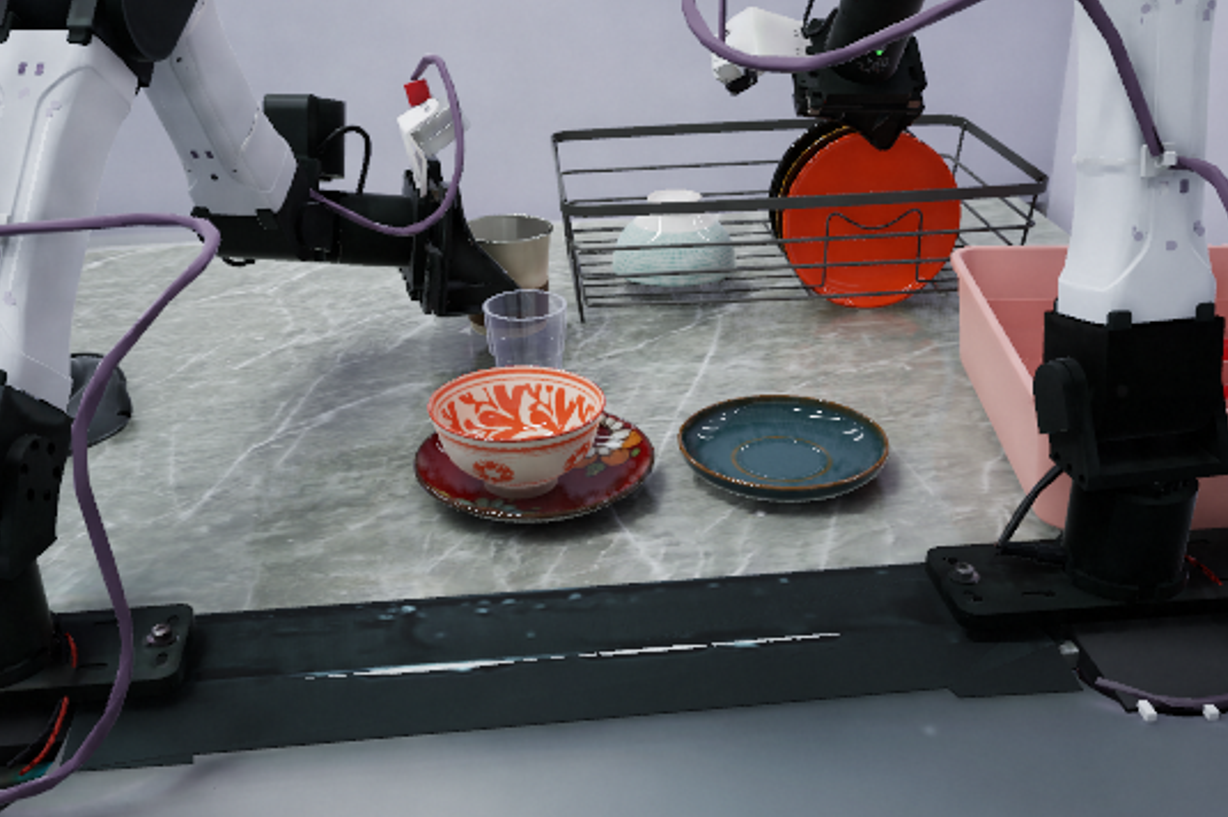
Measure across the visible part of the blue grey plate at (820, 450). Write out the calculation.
Actual span ≈ 14.0 cm
Opposite edges: (679, 448), (890, 448)
Span in the image = 890 − 679 = 211 px
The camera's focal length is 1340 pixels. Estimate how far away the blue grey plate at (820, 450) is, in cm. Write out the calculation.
Distance from the camera = focal length × actual span / span in the image = 1340 × 14.0 / 211 = 88.9 cm
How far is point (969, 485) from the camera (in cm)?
88.3
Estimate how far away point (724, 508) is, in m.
0.866
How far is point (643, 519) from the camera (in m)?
0.856
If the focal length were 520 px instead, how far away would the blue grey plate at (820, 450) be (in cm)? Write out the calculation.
Distance from the camera = focal length × actual span / span in the image = 520 × 14.0 / 211 = 34.5 cm
